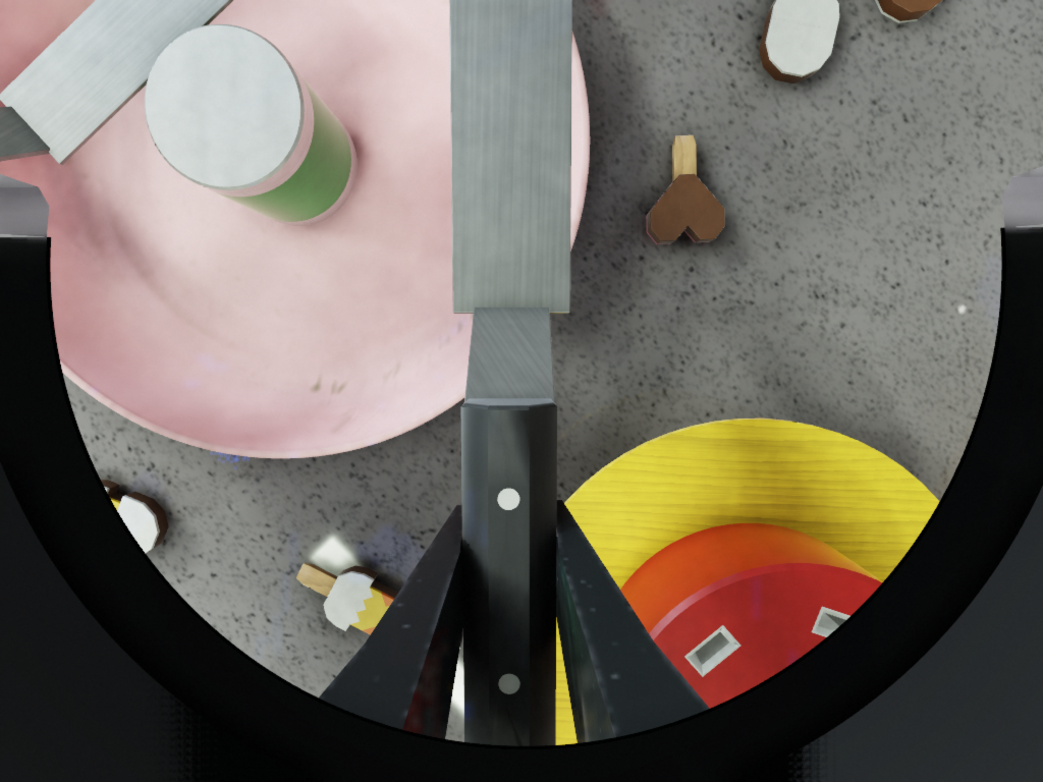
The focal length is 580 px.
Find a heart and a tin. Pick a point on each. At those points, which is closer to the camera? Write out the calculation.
Heart: pixel (675, 213), depth ≈ 23.2 cm
Tin: pixel (270, 125), depth ≈ 17.3 cm
Depths: 17.3 < 23.2
Answer: tin
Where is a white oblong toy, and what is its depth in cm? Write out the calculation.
Pixel: (792, 46)
Opposite edges: (763, 30), (833, 46)
Size in the image = sqrt((833 - 763)^2 + (46 - 30)^2) = 72 px
True size ≈ 2.7 cm
Depth = focal length * true size / size in the image = 580 * 2.7 / 72 = 21.8 cm
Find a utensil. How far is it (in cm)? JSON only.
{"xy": [516, 394], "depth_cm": 11.5}
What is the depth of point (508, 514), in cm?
10.4
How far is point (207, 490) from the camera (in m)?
0.251
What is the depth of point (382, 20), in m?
0.229
